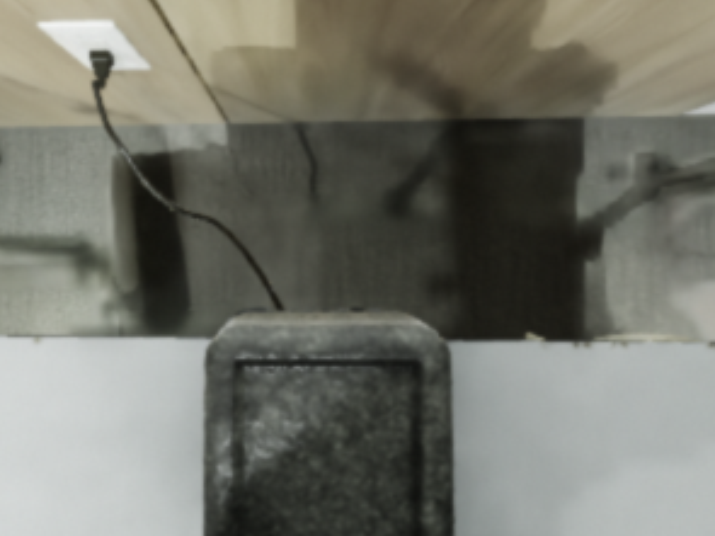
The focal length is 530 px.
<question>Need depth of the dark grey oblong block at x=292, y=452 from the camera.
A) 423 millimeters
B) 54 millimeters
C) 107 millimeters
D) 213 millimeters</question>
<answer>C</answer>
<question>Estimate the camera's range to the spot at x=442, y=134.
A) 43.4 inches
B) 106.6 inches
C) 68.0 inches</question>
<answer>A</answer>
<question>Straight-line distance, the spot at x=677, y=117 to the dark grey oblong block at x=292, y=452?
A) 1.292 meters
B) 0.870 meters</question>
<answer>A</answer>
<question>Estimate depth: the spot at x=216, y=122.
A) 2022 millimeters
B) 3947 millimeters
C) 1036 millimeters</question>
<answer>C</answer>
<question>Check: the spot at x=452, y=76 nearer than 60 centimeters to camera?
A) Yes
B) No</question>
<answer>B</answer>
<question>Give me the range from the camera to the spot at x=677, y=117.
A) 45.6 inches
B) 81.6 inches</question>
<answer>A</answer>
